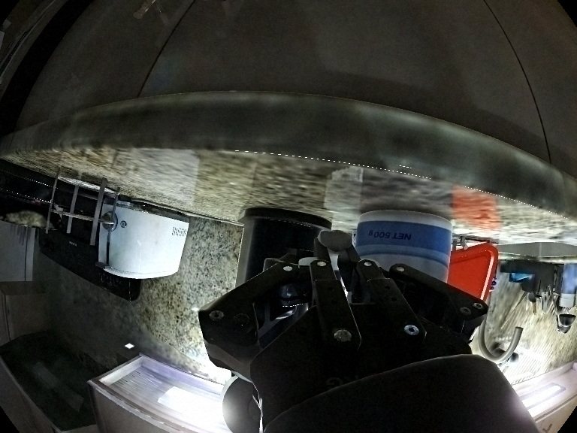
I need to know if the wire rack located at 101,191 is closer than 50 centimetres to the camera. Yes.
